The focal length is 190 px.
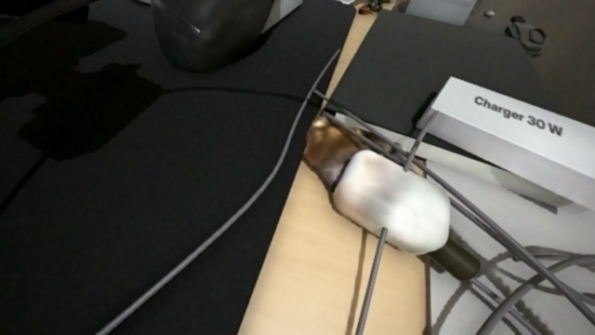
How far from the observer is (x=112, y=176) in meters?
0.09

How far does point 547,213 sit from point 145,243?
7.61 inches

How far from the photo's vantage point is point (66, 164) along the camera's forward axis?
9.2 cm

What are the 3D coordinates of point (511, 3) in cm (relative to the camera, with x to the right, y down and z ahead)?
(45.6, -35.0, 40.2)

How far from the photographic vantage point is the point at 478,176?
10.9cm

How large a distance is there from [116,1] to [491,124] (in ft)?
1.16

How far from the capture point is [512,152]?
9.0cm

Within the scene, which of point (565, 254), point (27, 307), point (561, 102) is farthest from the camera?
point (561, 102)

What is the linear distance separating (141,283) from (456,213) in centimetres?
14.0

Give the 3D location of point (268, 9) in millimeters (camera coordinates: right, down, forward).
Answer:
(-25, -134, 161)

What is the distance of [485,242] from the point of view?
0.09 metres

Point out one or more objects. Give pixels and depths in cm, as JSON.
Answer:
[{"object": "white charger box", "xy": [463, 118], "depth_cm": 9.5}, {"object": "thin cable", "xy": [191, 256], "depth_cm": 6.9}]

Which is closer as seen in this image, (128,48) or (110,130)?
(110,130)

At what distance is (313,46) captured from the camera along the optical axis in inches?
7.22

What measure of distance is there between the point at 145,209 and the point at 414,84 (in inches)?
7.07

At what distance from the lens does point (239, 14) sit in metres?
0.13

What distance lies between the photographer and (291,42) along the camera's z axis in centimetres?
18.5

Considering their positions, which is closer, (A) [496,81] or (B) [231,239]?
(B) [231,239]
